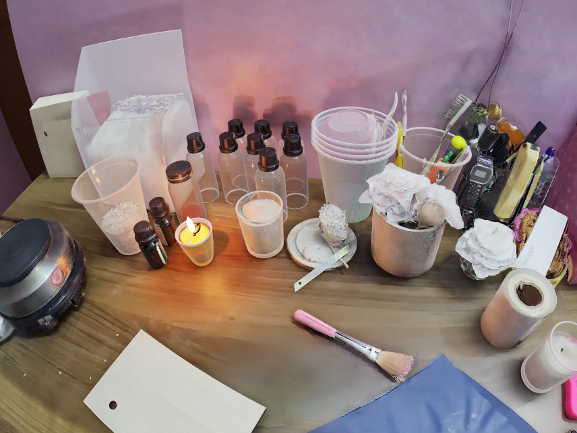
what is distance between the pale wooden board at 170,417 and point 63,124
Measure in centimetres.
Roughly 49.8 centimetres in a straight line.
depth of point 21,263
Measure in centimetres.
It's 28.3 centimetres away.
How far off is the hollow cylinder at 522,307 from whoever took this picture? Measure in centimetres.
About 22.8 centimetres from the camera.
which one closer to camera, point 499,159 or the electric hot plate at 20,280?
The electric hot plate at 20,280 is nearer the lens.
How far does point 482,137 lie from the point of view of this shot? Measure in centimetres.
Approximately 31.8 centimetres.
